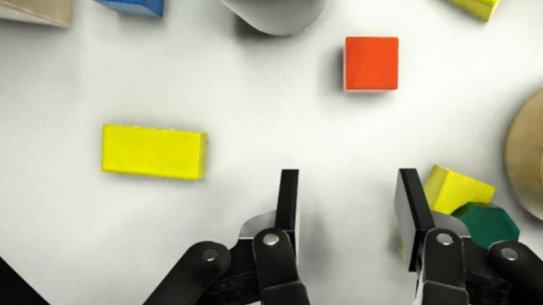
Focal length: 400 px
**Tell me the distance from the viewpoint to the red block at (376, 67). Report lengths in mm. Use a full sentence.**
The red block at (376, 67) lies at roughly 220 mm from the camera.

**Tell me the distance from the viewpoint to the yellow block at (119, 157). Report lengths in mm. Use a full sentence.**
The yellow block at (119, 157) lies at roughly 242 mm from the camera.

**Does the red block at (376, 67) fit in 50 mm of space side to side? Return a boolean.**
True

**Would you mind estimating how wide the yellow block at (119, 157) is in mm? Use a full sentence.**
The yellow block at (119, 157) measures 30 mm across.

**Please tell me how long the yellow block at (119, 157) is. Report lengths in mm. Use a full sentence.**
The actual length of the yellow block at (119, 157) is close to 61 mm.

